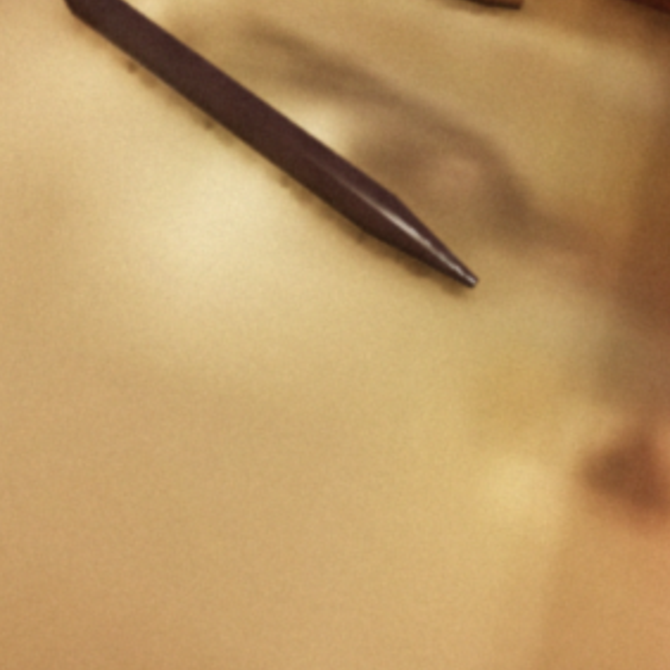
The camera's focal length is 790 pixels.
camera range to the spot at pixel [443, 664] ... 12 cm
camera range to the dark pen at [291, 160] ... 14 cm
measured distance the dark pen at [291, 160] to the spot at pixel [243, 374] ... 4 cm
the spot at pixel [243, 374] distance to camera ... 13 cm
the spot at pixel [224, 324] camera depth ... 14 cm
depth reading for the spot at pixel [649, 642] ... 12 cm
